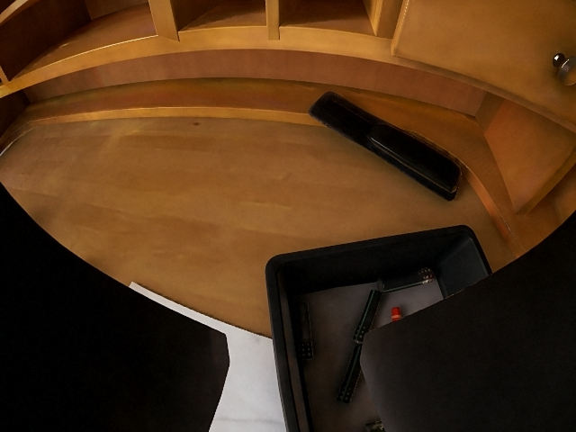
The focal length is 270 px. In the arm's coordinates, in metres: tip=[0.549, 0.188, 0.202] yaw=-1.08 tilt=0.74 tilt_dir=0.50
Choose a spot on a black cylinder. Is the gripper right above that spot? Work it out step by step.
Black cylinder: pixel (367, 314)
Going straight down, the gripper lands at: (292, 356)
Offset right in the picture ≈ 0.058 m
Offset up in the picture ≈ 0.030 m
Picture right, in the arm's axes = (cos(yaw), sin(yaw)) = (cos(-1.08), sin(-1.08)) = (0.471, -0.882)
Picture up, in the arm's axes = (-sin(yaw), cos(yaw)) = (0.882, 0.471)
Move = offset right * picture right + offset up * picture up = 0.058 * (0.471, -0.882) + 0.030 * (0.882, 0.471) = (0.054, -0.037) m
Target = tip + move = (0.549, 0.188) + (0.054, -0.037) = (0.603, 0.151) m
Distance to move = sqrt(0.054^2 + (-0.037)^2) = 0.065 m
Lined up (within 0.02 m)? 0.065 >= 0.02, so no
